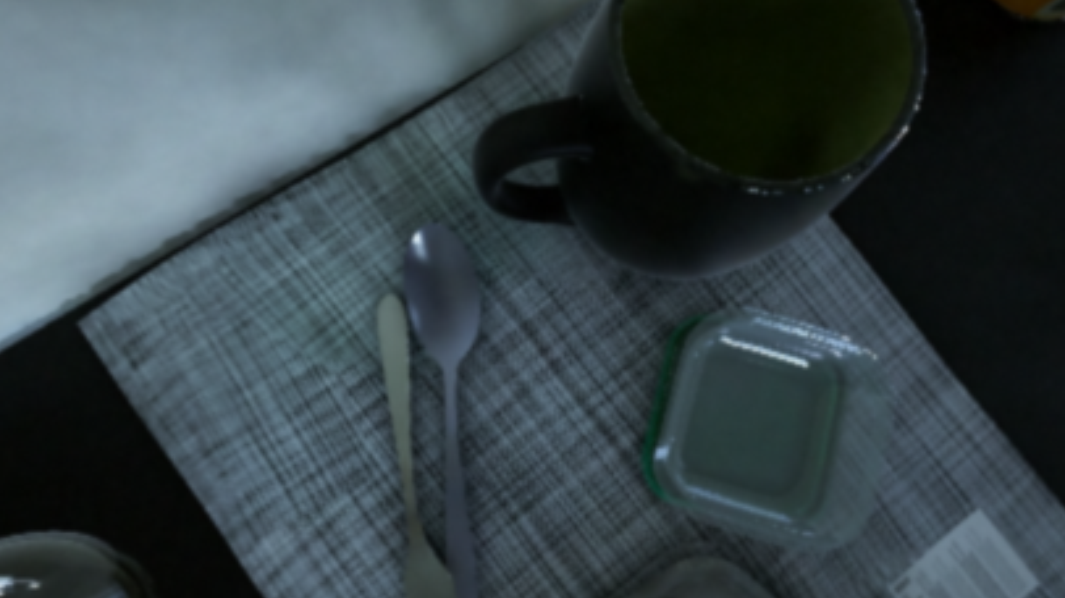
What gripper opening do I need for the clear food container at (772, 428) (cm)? about 9 cm
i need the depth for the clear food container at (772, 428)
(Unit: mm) about 216 mm
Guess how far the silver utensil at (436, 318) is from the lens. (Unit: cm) about 22 cm
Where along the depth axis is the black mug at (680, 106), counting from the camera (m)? about 0.22 m
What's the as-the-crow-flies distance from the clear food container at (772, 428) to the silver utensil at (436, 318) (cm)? about 17 cm
